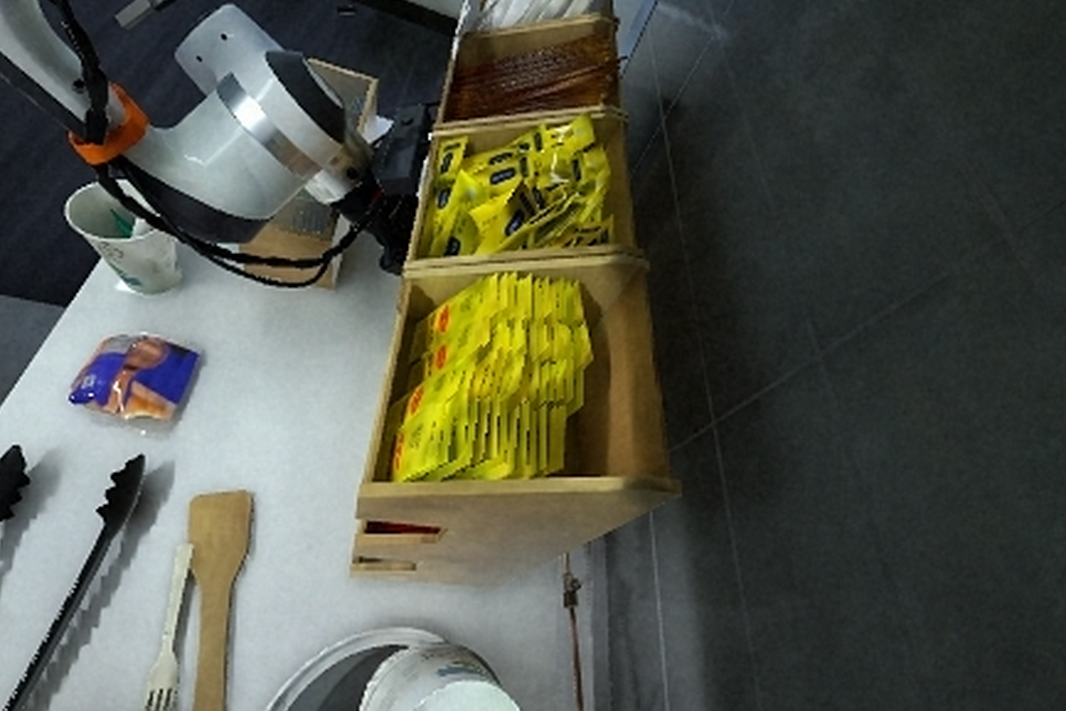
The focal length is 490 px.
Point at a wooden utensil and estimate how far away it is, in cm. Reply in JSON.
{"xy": [210, 537], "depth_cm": 49.4}
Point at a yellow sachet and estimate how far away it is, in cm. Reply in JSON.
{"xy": [466, 311], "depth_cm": 33.1}
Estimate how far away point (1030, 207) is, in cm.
20.5
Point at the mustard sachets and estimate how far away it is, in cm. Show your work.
Location: (540, 348)
Endpoints: (455, 367), (570, 415)
Span in pixels = sqrt((570 - 455)**2 + (415 - 367)**2) = 125 px
Real span ~ 7.5 cm
Depth = focal length * real span / span in pixels = 490 * 7.5 / 125 = 29.4 cm
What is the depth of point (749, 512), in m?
0.326
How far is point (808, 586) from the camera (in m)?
0.272
